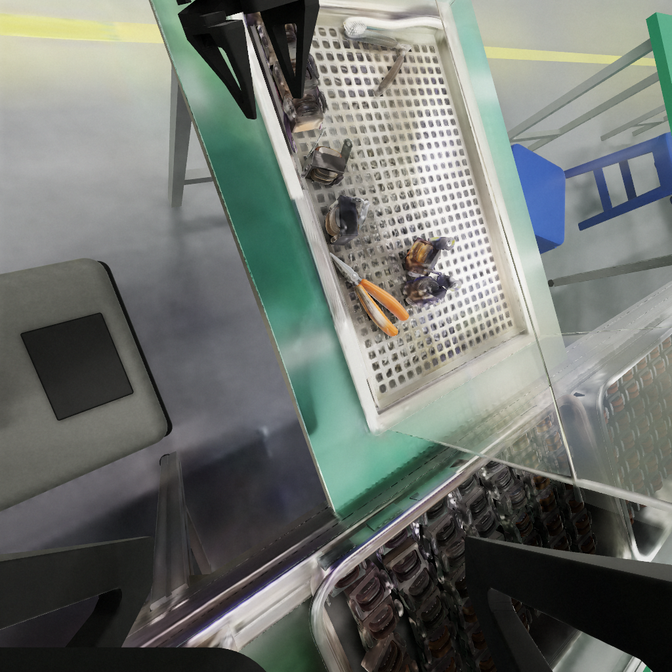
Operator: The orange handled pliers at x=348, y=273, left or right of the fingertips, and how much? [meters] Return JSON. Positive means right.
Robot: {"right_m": 0.024}
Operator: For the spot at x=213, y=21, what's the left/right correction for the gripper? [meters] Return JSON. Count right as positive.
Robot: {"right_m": -0.090}
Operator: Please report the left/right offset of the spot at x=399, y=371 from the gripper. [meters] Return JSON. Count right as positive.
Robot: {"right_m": 0.102}
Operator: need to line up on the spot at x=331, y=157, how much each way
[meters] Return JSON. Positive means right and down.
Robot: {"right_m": 0.001, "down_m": -0.317}
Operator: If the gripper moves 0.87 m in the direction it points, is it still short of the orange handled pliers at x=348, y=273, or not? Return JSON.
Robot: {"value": false}
